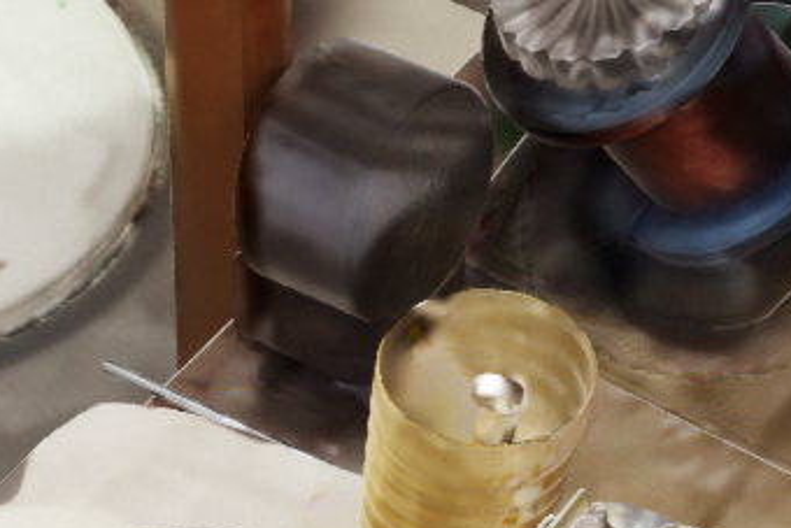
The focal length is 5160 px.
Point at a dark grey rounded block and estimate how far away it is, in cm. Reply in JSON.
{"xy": [343, 203], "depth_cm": 261.6}
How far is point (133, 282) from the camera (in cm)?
311.5
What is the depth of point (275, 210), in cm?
263.8
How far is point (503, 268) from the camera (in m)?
2.791
